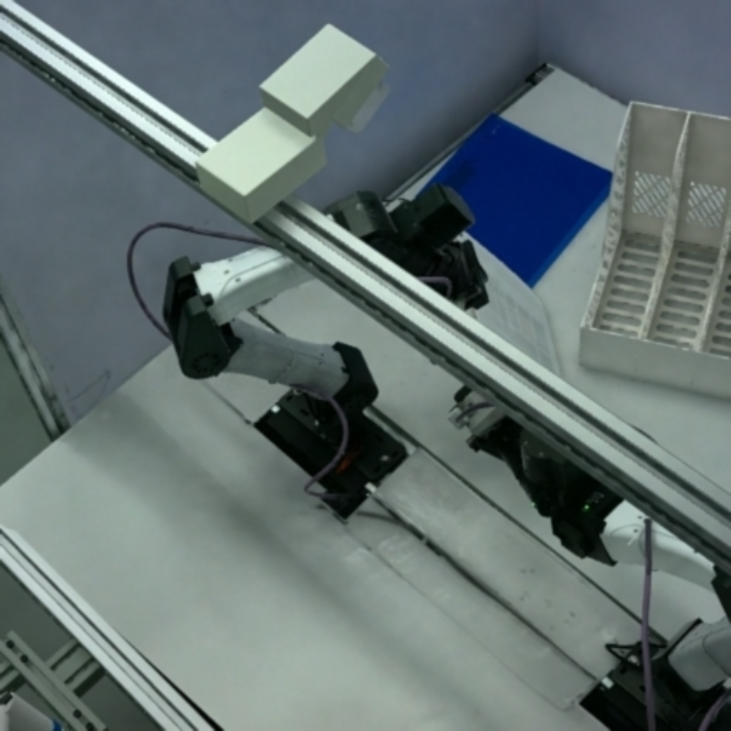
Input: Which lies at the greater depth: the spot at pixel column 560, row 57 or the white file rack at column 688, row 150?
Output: spot at pixel column 560, row 57
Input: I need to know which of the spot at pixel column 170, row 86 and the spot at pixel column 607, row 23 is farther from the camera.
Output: spot at pixel column 607, row 23
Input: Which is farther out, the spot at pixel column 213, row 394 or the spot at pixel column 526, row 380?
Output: spot at pixel column 213, row 394
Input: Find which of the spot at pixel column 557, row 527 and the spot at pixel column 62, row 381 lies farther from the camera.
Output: spot at pixel column 62, row 381
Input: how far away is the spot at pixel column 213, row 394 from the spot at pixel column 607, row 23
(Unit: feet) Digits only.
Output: 2.9
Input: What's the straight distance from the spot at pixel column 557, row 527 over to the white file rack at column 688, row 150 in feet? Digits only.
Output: 2.3
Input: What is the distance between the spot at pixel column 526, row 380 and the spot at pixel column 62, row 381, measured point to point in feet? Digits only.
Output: 3.9
